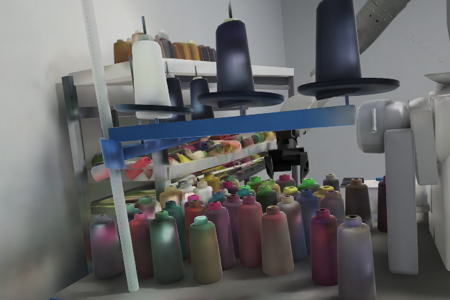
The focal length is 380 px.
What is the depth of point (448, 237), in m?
0.643
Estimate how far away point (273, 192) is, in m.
0.896
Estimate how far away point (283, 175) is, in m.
1.024
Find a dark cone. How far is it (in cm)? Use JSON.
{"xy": [333, 19], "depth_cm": 45.5}
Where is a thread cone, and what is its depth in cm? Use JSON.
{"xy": [351, 239], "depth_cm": 55.8}
